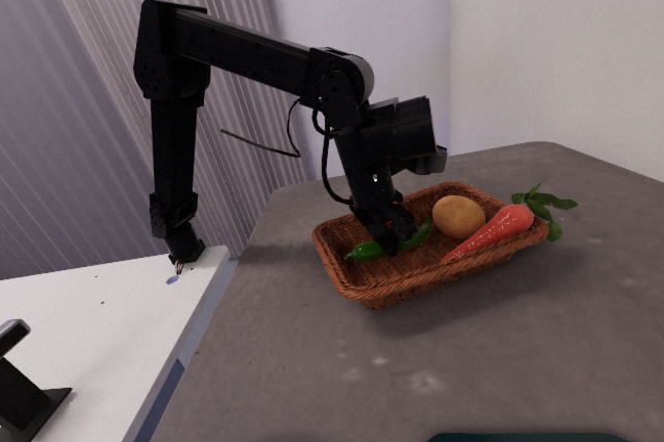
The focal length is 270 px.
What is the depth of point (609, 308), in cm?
30.1
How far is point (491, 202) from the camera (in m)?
0.420
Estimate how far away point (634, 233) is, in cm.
38.5
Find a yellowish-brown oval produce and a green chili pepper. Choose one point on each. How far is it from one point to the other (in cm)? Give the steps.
Yellowish-brown oval produce: at (460, 212), depth ≈ 40.4 cm
Green chili pepper: at (364, 251), depth ≈ 39.8 cm
Offset across the image ≈ 15.6 cm
Depth offset = 40.4 − 39.8 = 0.6 cm
Distance = √(offset across the image² + depth offset²) = √(15.6² + 0.6²) = 15.6 cm
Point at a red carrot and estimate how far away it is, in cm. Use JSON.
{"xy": [512, 216], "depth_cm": 34.8}
